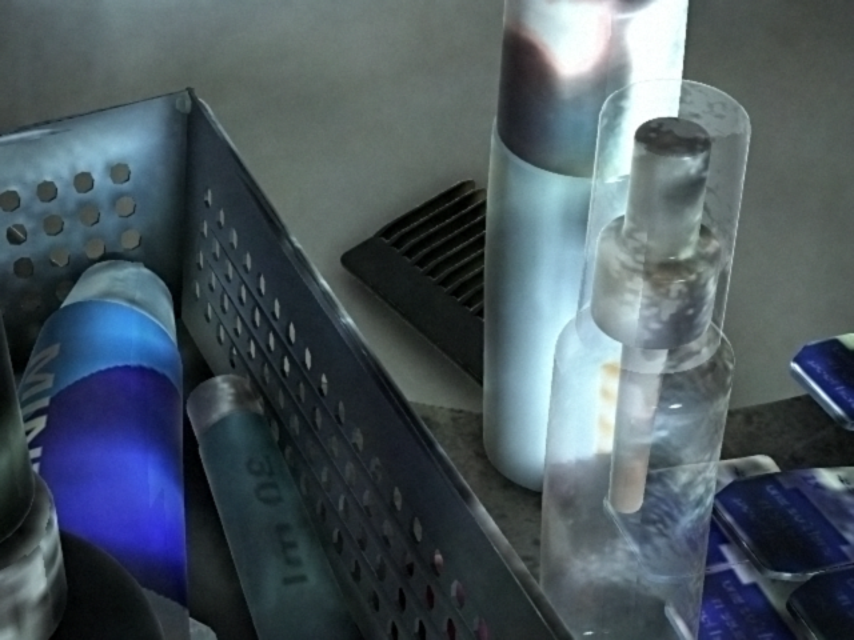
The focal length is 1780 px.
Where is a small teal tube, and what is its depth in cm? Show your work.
Pixel: (272, 506)
Edges: (225, 534), (302, 501)
Apparent span = sqrt((302 - 225)^2 + (534 - 501)^2) = 84 px
Real span ≈ 1.7 cm
Distance = focal length * real span / apparent span = 1780 * 1.7 / 84 = 36.0 cm
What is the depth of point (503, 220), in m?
0.352
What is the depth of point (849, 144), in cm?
65.0
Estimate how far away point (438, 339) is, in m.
0.633
